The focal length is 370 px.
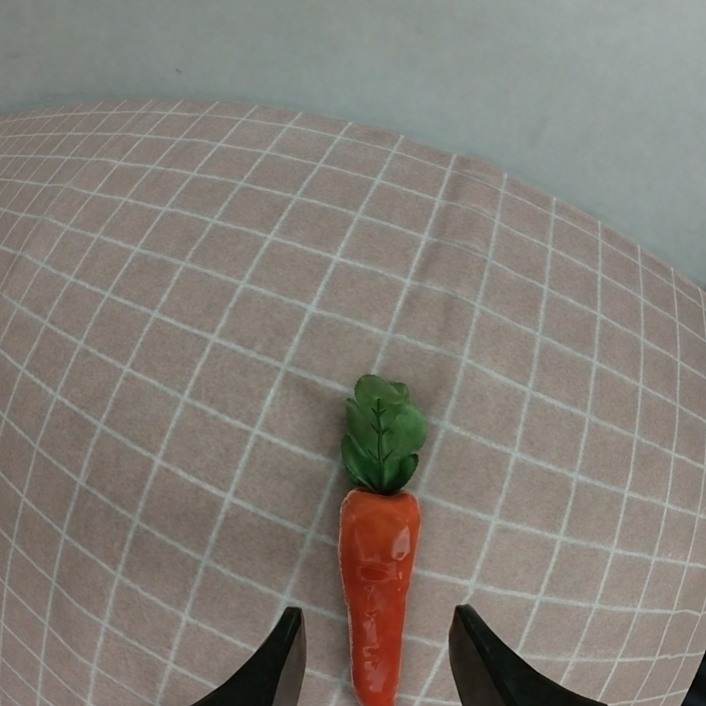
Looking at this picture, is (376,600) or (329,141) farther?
(329,141)

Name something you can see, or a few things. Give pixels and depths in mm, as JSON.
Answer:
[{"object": "orange carrot", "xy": [384, 437], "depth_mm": 158}]

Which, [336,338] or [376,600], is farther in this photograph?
[336,338]

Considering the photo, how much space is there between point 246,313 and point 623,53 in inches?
11.80

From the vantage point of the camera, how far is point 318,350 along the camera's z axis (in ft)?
0.673

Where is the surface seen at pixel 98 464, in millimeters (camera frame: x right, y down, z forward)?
(-155, 65, 177)

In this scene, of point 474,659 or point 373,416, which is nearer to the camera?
point 474,659

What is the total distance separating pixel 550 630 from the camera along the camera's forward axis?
0.496ft

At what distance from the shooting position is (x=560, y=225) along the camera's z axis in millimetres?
249

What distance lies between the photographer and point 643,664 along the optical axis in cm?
13.4

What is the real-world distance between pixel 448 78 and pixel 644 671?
0.470 metres

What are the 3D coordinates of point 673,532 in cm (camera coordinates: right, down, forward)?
(23.3, 12.8, 16.9)

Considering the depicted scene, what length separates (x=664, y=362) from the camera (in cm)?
21.4

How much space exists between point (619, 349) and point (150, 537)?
328 millimetres

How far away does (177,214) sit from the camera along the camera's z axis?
0.779 feet

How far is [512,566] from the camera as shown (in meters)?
0.167

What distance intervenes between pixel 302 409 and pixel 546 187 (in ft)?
0.888

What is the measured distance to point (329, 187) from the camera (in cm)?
24.7
